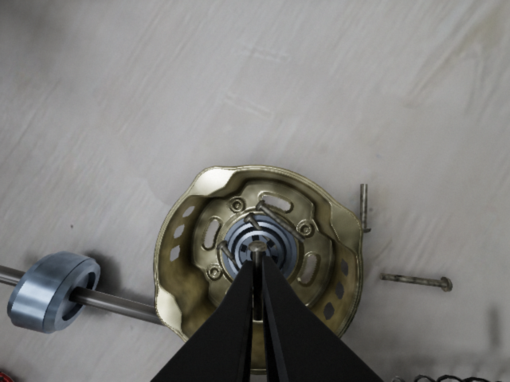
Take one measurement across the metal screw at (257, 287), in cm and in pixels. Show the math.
Real size ≈ 3.3 cm
Opposite edges: (257, 240), (257, 320)
Size in the image = 320 - 240 = 80 px
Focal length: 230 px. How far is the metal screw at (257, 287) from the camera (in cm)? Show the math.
Distance = focal length * real size / size in the image = 230 * 3.3 / 80 = 9.5 cm
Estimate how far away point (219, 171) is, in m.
0.10
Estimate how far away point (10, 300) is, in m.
0.11
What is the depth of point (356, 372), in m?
0.04
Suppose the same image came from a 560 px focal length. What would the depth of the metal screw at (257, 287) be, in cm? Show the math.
Distance = focal length * real size / size in the image = 560 * 3.3 / 80 = 23.1 cm
